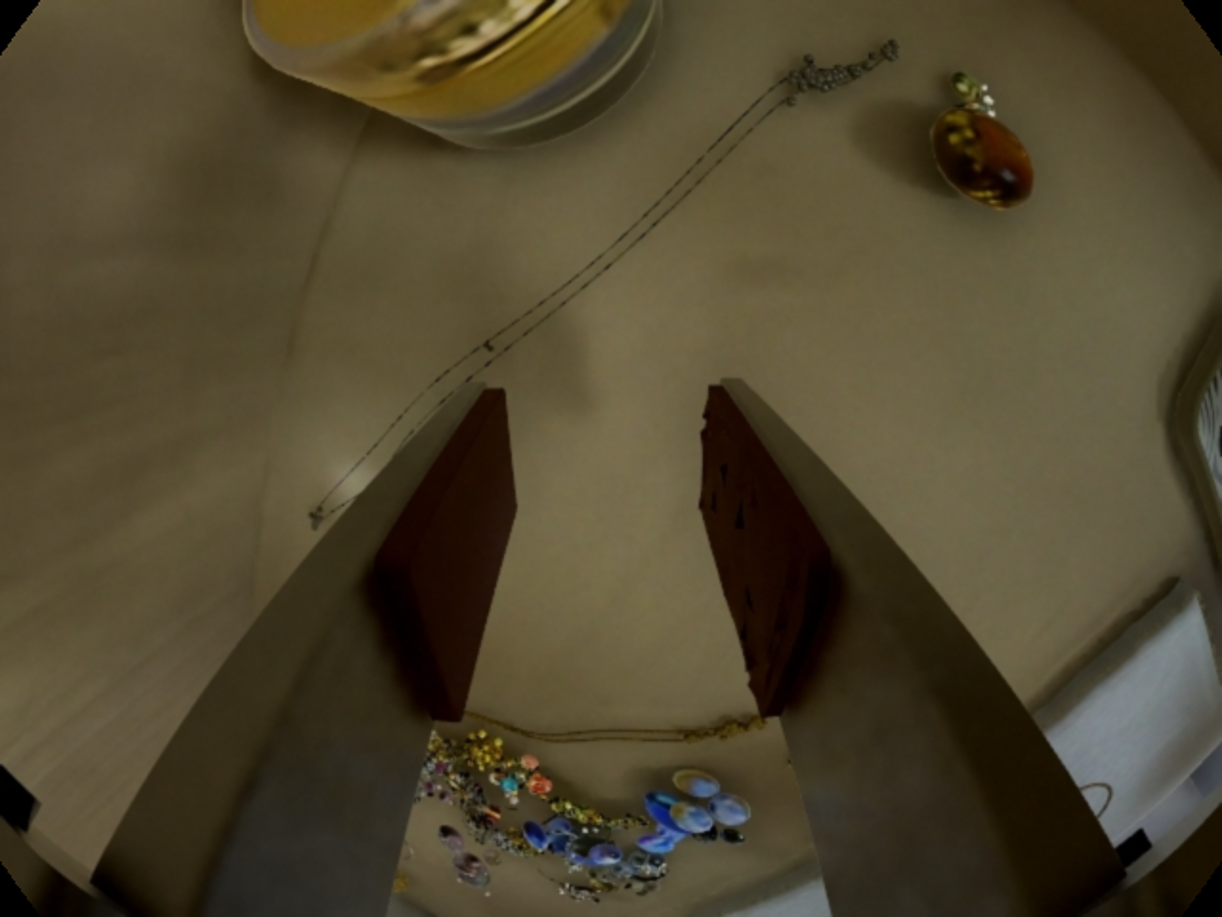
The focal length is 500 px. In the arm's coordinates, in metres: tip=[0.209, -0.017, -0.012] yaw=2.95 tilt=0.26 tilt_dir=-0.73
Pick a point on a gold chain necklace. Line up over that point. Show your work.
Gold chain necklace: at (734, 725)
Spot straight below the gripper: (640, 404)
Gap right in the picture ≈ 0.029 m
Gap up in the picture ≈ -0.090 m
Picture right, in the arm's axes = (cos(yaw), sin(yaw)) = (cos(2.95), sin(2.95)) = (-0.982, 0.190)
Picture up, in the arm's axes = (-sin(yaw), cos(yaw)) = (-0.190, -0.982)
Move = gap right × picture right + gap up × picture up = 0.029 × (-0.982, 0.190) + (-0.090) × (-0.190, -0.982) = (-0.011, 0.094) m
Goal = tip + move = (0.209, -0.017) + (-0.011, 0.094) = (0.198, 0.077) m
Length of the move = √((-0.011)² + 0.094²) = 0.095 m
Lined up already (within 0.02 m)? 0.095 ≥ 0.02, so no
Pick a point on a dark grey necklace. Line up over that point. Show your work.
Dark grey necklace: at (839, 71)
Spot straight below the gripper: (640, 404)
Gap right in the picture ≈ 0.044 m
Gap up in the picture ≈ 0.075 m
Picture right, in the arm's axes = (cos(yaw), sin(yaw)) = (cos(2.95), sin(2.95)) = (-0.982, 0.190)
Picture up, in the arm's axes = (-sin(yaw), cos(yaw)) = (-0.190, -0.982)
Move = gap right × picture right + gap up × picture up = 0.044 × (-0.982, 0.190) + 0.075 × (-0.190, -0.982) = (-0.057, -0.065) m
Goal = tip + move = (0.209, -0.017) + (-0.057, -0.065) = (0.152, -0.082) m
Length of the move = √((-0.057)² + (-0.065)²) = 0.086 m
Lined up already (within 0.02 m)? 0.086 ≥ 0.02, so no
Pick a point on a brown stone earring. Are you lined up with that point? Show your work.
Brown stone earring: at (980, 153)
Spot straight below the gripper: (640, 404)
Gap right in the picture ≈ 0.067 m
Gap up in the picture ≈ 0.055 m
Picture right, in the arm's axes = (cos(yaw), sin(yaw)) = (cos(2.95), sin(2.95)) = (-0.982, 0.190)
Picture up, in the arm's axes = (-sin(yaw), cos(yaw)) = (-0.190, -0.982)
Move = gap right × picture right + gap up × picture up = 0.067 × (-0.982, 0.190) + 0.055 × (-0.190, -0.982) = (-0.076, -0.041) m
Goal = tip + move = (0.209, -0.017) + (-0.076, -0.041) = (0.133, -0.058) m
Length of the move = √((-0.076)² + (-0.041)²) = 0.086 m
Lined up (within 0.02 m)? 0.086 ≥ 0.02, so no
